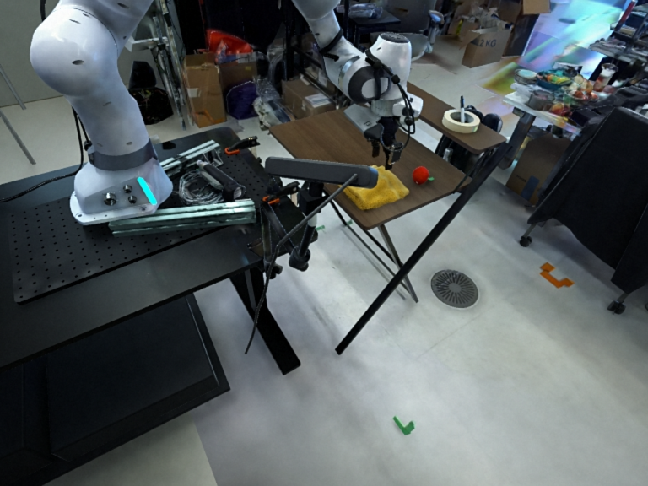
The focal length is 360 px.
| viewer distance to the white tape roll seen at (451,116) | 1.18 m |
| front-most of the spot at (570,332), the spot at (197,263) | the spot at (197,263) |
| the spot at (38,245) distance from lens | 0.81 m |
| measured depth of the spot at (386,357) | 1.50 m |
| farther from lens, the spot at (505,251) or the spot at (635,189) | the spot at (505,251) |
| the spot at (162,155) depth | 1.08 m |
| true distance the white tape roll seen at (451,116) to the spot at (197,263) | 0.93 m |
